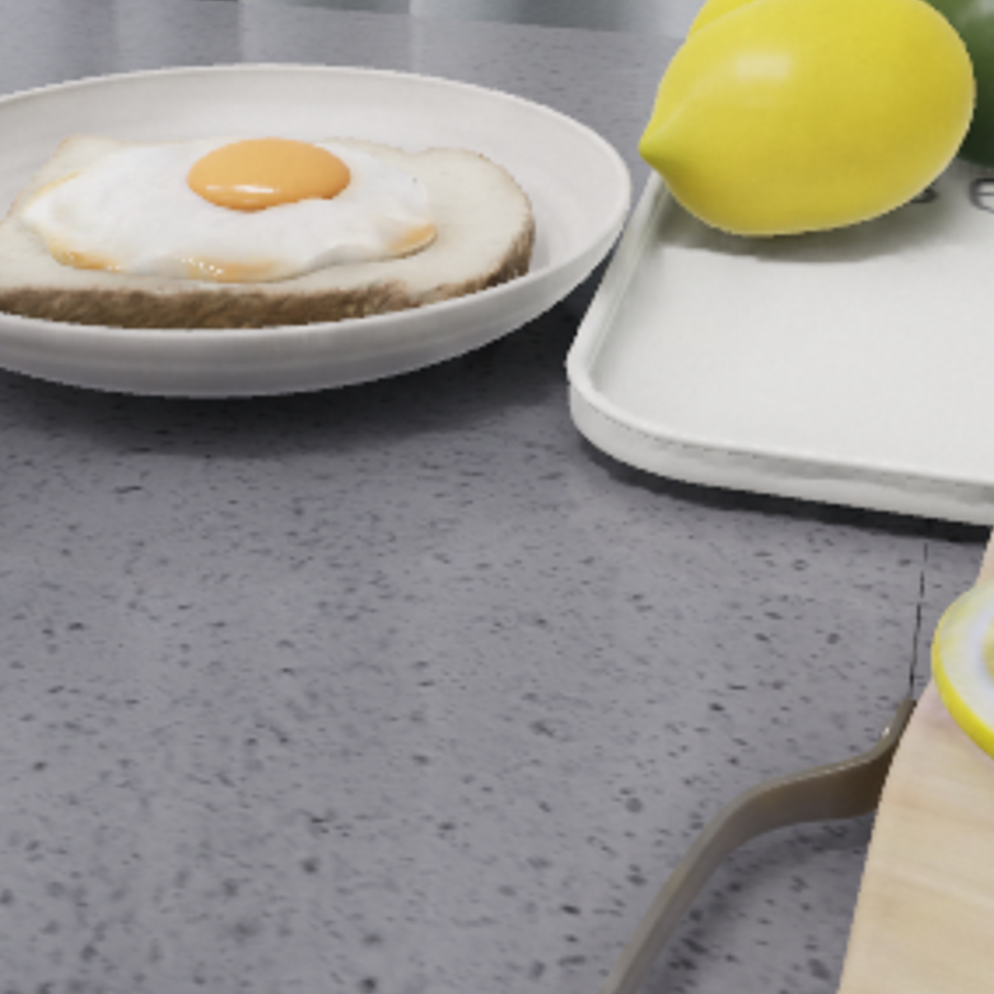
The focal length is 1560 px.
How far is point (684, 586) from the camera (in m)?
0.280
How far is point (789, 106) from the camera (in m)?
0.371
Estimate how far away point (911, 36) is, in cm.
37.7
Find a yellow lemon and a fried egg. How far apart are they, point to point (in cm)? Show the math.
Yellow lemon: pixel (761, 159), depth: about 37.7 cm
Fried egg: pixel (131, 211), depth: about 36.8 cm
Gap in the image plane: about 15.2 cm
Depth gap = 37.7 - 36.8 = 0.9 cm
Distance = sqrt(gap in the image plane^2 + depth gap^2) = sqrt(15.2^2 + 0.9^2) = 15.2 cm
